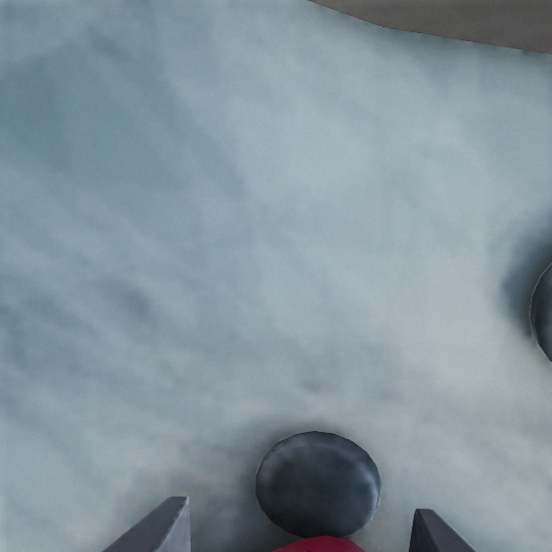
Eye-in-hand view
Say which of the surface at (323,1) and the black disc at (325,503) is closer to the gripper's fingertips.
the black disc at (325,503)
